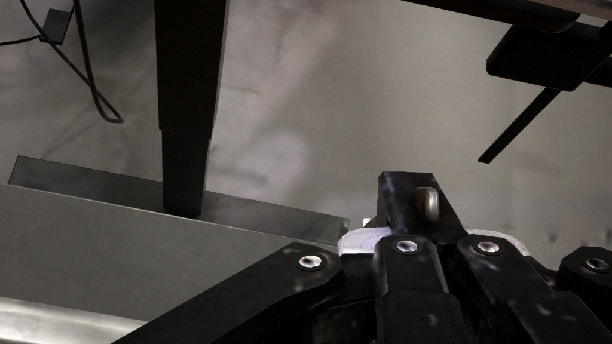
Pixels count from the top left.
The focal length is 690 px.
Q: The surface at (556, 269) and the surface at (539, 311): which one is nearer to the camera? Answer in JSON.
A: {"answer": "surface at (539, 311)"}
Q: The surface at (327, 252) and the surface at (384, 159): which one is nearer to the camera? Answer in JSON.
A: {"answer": "surface at (327, 252)"}
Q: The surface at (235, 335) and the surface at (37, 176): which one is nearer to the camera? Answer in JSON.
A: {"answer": "surface at (235, 335)"}
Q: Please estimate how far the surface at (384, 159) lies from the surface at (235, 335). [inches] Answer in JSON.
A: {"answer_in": 50.5}
